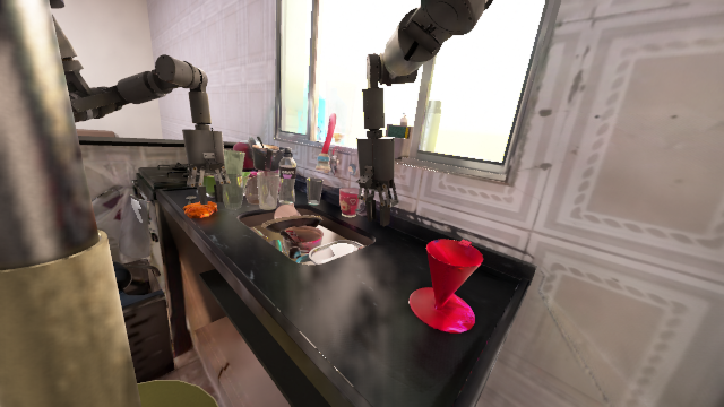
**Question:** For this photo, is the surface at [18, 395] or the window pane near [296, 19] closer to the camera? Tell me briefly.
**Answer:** The closer one is the surface at [18, 395].

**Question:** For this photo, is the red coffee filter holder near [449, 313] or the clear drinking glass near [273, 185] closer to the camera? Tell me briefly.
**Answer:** The closer one is the red coffee filter holder.

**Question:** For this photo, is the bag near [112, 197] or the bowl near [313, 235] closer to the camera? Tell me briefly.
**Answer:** The closer one is the bowl.

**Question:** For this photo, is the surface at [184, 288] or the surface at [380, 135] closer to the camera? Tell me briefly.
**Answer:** The closer one is the surface at [380, 135].

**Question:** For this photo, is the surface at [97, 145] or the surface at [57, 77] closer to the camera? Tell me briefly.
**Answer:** The closer one is the surface at [57, 77].

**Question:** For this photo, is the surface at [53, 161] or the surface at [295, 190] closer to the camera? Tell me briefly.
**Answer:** The closer one is the surface at [53, 161].

